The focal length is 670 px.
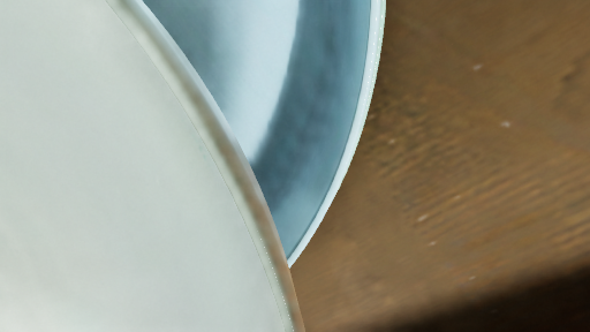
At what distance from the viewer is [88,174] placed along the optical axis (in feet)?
0.343

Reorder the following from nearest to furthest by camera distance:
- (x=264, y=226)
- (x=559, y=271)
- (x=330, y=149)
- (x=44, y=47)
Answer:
1. (x=264, y=226)
2. (x=44, y=47)
3. (x=330, y=149)
4. (x=559, y=271)

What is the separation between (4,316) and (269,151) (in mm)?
59

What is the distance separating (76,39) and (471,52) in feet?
0.249

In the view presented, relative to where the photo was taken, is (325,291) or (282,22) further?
(325,291)

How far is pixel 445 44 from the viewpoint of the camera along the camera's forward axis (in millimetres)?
134

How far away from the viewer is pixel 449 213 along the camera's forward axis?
146 millimetres

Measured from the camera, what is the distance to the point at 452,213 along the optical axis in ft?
0.479

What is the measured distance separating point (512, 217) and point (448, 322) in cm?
3.1

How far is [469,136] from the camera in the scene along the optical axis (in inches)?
5.47

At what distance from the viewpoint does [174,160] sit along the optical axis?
0.099 meters

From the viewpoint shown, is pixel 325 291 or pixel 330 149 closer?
pixel 330 149

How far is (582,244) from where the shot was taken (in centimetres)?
14.0

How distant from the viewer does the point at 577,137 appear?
133 mm

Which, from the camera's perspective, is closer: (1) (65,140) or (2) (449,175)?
(1) (65,140)

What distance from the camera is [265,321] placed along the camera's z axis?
103 mm

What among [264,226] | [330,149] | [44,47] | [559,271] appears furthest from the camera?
[559,271]

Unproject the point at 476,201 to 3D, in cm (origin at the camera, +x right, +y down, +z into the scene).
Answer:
(3.9, 0.8, 14.3)

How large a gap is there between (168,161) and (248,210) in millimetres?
29

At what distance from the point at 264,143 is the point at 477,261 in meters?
0.054

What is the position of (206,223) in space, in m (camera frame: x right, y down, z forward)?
(-0.013, 0.009, 0.101)

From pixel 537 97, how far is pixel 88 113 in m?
0.086

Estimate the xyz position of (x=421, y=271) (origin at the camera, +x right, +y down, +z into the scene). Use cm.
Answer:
(2.9, 2.4, 15.3)
